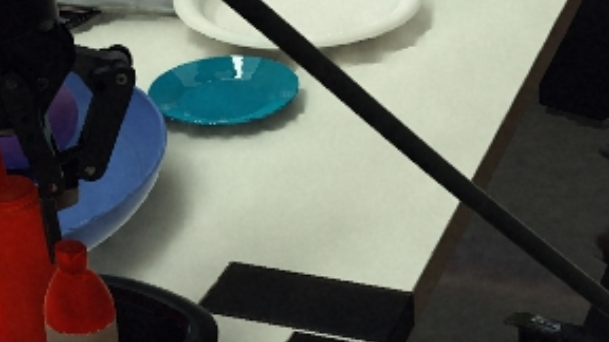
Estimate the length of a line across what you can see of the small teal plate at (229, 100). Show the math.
Real size ≈ 9.8 cm
Opposite edges: (148, 89), (298, 89)
Size in the image = 298 − 148 = 150 px
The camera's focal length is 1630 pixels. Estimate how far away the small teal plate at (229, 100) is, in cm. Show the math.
Depth = focal length × real size / size in the image = 1630 × 9.8 / 150 = 106.5 cm
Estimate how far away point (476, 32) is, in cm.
116.2
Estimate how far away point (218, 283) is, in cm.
88.9
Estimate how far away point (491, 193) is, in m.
2.465
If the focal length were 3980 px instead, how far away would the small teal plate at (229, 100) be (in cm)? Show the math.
Depth = focal length × real size / size in the image = 3980 × 9.8 / 150 = 260.0 cm
